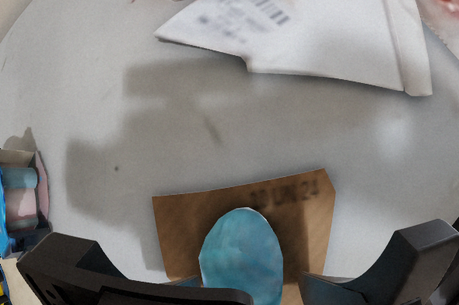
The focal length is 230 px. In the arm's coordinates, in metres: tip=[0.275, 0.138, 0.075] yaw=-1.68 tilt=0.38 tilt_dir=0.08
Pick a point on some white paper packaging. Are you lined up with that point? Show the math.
White paper packaging: at (358, 33)
Going straight down, the gripper lands at: (249, 274)
Offset right in the picture: about 0.093 m
Offset up in the picture: about 0.178 m
Picture right, in the arm's axes = (cos(yaw), sin(yaw)) = (cos(-1.68), sin(-1.68)) = (-0.109, -0.994)
Picture up, in the arm's axes = (-sin(yaw), cos(yaw)) = (0.994, -0.109)
Move = offset right * picture right + offset up * picture up = 0.093 * (-0.109, -0.994) + 0.178 * (0.994, -0.109) = (0.167, -0.112) m
New position = tip + move = (0.275, 0.138) + (0.167, -0.112) = (0.442, 0.026) m
Length of the move = sqrt(0.167^2 + (-0.112)^2) = 0.201 m
Lined up (within 0.02 m)? 0.201 >= 0.02, so no
